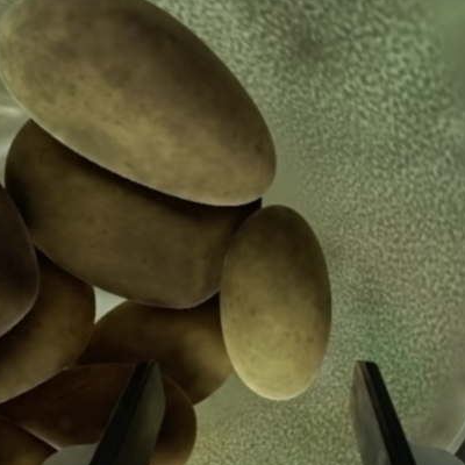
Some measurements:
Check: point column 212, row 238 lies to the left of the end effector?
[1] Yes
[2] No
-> 1
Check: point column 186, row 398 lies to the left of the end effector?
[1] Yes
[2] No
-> 1
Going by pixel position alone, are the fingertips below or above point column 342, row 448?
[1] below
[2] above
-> 2
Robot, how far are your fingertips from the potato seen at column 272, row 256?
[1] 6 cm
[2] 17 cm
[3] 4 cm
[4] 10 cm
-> 3
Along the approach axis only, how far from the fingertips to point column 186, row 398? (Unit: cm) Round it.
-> 2 cm
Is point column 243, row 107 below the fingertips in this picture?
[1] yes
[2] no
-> 2
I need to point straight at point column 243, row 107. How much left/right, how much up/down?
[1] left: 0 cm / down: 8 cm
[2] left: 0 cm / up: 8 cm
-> 2
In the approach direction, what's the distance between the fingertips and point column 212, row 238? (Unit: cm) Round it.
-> 3 cm
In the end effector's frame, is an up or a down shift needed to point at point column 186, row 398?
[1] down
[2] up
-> 1
